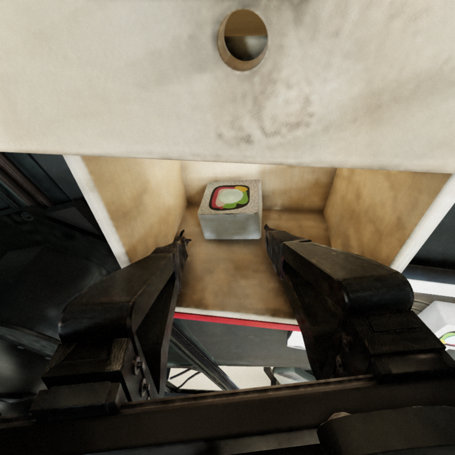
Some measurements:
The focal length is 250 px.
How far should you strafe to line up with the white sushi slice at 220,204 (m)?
left 0.003 metres
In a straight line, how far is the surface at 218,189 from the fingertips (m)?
0.035 metres
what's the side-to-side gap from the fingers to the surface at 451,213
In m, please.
right 0.166 metres
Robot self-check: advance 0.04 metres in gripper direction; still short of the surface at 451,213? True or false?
false
